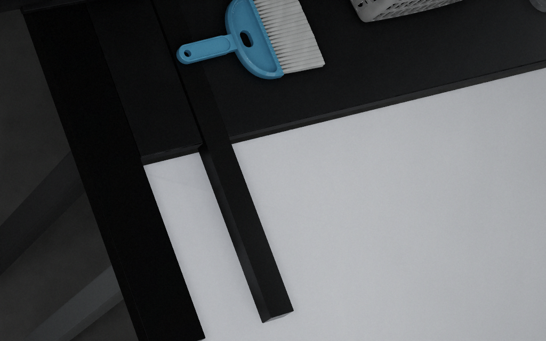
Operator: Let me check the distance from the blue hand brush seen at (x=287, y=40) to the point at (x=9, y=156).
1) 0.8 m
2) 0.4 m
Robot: 1
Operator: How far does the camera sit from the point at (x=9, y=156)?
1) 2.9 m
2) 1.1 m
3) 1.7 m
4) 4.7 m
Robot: 1
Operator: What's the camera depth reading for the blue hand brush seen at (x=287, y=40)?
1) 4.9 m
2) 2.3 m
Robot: 2
